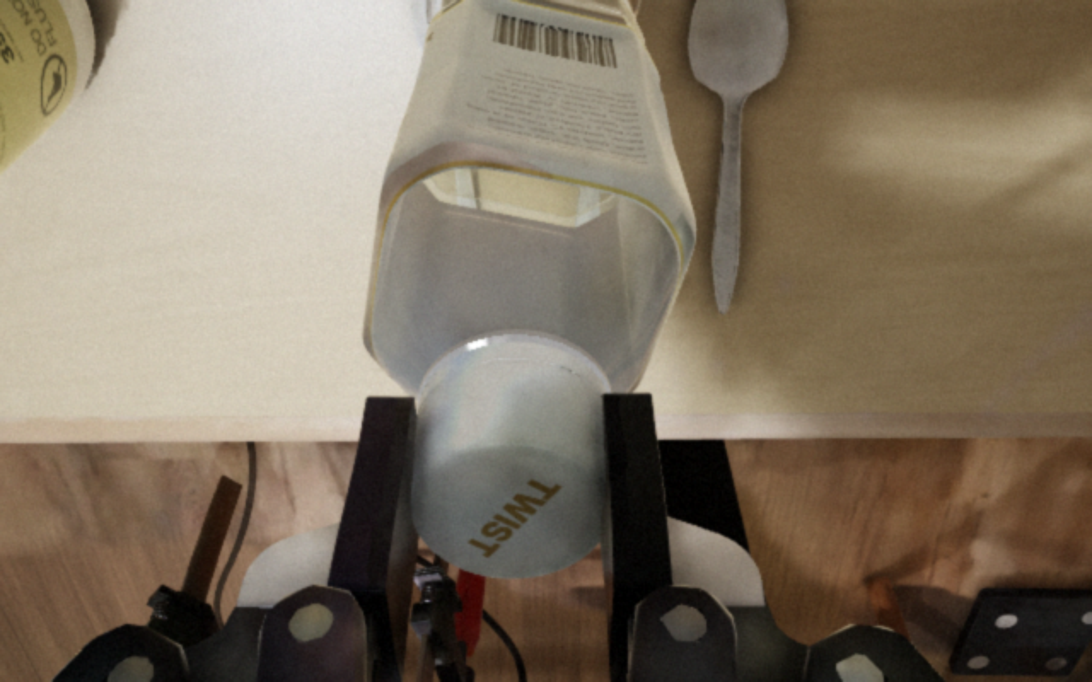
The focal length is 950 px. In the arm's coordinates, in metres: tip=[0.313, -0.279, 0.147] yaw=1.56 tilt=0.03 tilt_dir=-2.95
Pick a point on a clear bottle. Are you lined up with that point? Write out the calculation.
Clear bottle: pixel (579, 176)
Going straight down, the gripper lands at: (530, 94)
Gap right in the picture ≈ 0.011 m
Gap up in the picture ≈ 0.028 m (measured in the arm's xy plane; from this camera angle, the point appears below the landing spot)
Picture right, in the arm's axes = (cos(yaw), sin(yaw)) = (cos(1.56), sin(1.56)) = (0.011, 1.000)
Picture up, in the arm's axes = (-sin(yaw), cos(yaw)) = (-1.000, 0.011)
Move = gap right * picture right + gap up * picture up = 0.011 * (0.011, 1.000) + 0.028 * (-1.000, 0.011) = (-0.028, 0.011) m
New position = tip + move = (0.313, -0.279) + (-0.028, 0.011) = (0.285, -0.268) m
Length of the move = sqrt((-0.028)^2 + 0.011^2) = 0.030 m
Lined up (within 0.02 m)? 0.030 >= 0.02, so no
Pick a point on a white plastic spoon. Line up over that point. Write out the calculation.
White plastic spoon: pixel (736, 46)
Going straight down, the gripper lands at: (530, 94)
Gap right in the picture ≈ 0.072 m
Gap up in the picture ≈ -0.012 m (measured in the arm's xy plane; from this camera angle, the point appears above the landing spot)
Picture right, in the arm's axes = (cos(yaw), sin(yaw)) = (cos(1.56), sin(1.56)) = (0.011, 1.000)
Picture up, in the arm's axes = (-sin(yaw), cos(yaw)) = (-1.000, 0.011)
Move = gap right * picture right + gap up * picture up = 0.072 * (0.011, 1.000) + (-0.012) * (-1.000, 0.011) = (0.013, 0.072) m
New position = tip + move = (0.313, -0.279) + (0.013, 0.072) = (0.326, -0.207) m
Length of the move = sqrt(0.013^2 + 0.072^2) = 0.073 m
Already lined up (within 0.02 m)? 0.073 >= 0.02, so no
